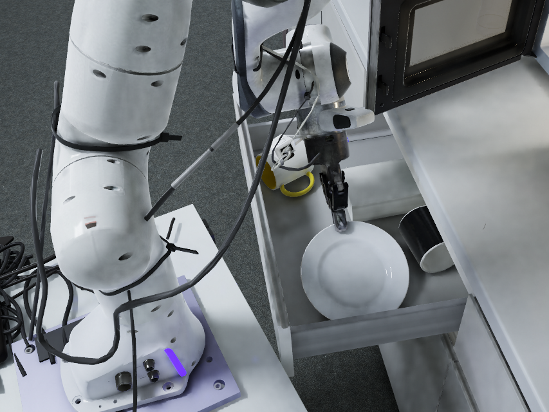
estimated 3D distance, point column 17, row 277 to the white plate at pixel column 343, row 271 = 586 millimeters
camera range to the white plate at pixel column 343, row 271 = 1062 millimeters
estimated depth of point column 517, row 325 = 770 millimeters
